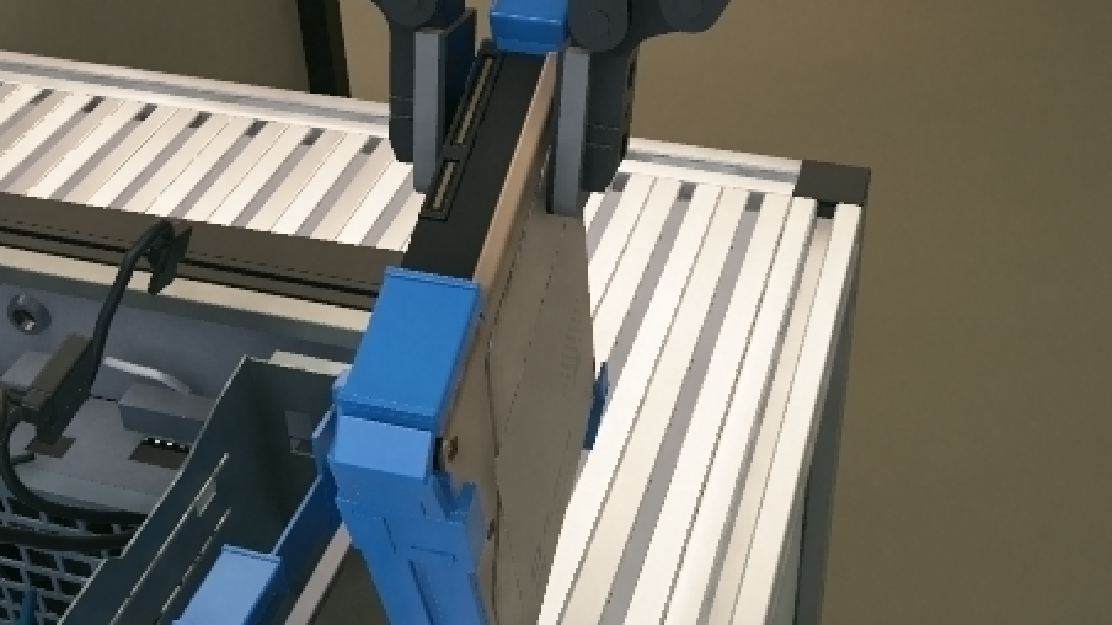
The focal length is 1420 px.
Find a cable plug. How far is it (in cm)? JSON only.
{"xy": [168, 262], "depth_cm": 44.4}
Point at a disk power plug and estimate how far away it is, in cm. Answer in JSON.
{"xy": [43, 404], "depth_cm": 36.7}
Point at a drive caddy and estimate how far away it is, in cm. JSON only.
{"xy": [495, 436], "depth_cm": 28.8}
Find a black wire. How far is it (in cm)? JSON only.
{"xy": [72, 513], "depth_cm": 45.6}
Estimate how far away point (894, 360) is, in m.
1.917
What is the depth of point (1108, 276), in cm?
204.8
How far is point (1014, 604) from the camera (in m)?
1.577
